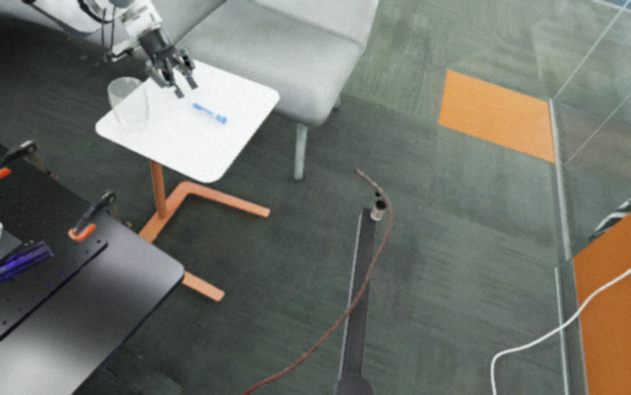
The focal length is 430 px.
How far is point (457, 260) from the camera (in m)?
1.802
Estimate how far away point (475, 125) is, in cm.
239.7
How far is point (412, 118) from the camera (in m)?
2.337
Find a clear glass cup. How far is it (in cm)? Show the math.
Position in the image: (128, 90)
Opposite edges: (123, 78), (136, 129)
Size in pixels = sqrt((136 - 123)^2 + (129 - 78)^2) = 53 px
Physical size: about 12.5 cm
Distance from the camera = focal length * physical size / size in pixels = 430 * 12.5 / 53 = 101.4 cm
